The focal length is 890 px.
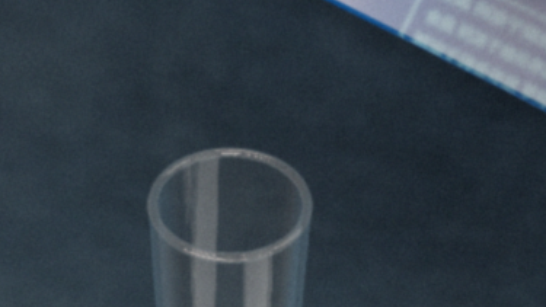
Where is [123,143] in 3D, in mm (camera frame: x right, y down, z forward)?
(-42, -3, 247)

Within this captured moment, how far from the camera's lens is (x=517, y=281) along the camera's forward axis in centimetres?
25.8

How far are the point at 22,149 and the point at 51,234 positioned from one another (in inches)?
1.04

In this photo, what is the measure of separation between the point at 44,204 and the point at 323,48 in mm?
90

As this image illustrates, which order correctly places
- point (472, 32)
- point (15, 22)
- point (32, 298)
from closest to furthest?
1. point (472, 32)
2. point (15, 22)
3. point (32, 298)

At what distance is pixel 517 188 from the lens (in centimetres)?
25.0

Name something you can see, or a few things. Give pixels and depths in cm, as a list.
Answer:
- clear glass tube (222, 253): 10.1 cm

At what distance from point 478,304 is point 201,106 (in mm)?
100

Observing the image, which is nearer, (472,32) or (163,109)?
(472,32)

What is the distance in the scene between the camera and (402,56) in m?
0.240

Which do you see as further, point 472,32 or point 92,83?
point 92,83

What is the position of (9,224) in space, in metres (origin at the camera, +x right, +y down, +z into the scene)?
(-0.076, 0.021, 0.254)

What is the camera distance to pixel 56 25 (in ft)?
0.781

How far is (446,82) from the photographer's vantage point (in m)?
0.242

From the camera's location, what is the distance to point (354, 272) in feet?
0.846

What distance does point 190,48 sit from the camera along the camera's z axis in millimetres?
240

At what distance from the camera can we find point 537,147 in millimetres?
247

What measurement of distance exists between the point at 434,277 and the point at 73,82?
4.60 inches
